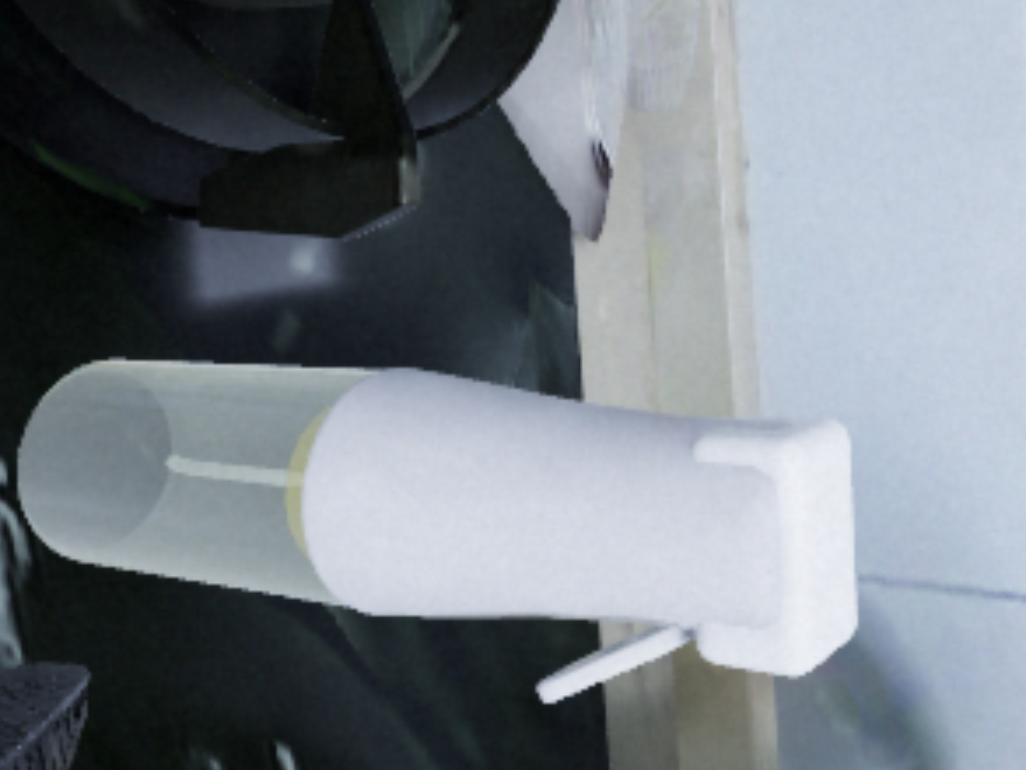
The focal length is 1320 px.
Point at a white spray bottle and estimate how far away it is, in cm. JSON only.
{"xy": [208, 463], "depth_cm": 27.1}
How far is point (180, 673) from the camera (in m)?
0.35
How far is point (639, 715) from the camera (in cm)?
55.4
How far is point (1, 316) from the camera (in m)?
0.31
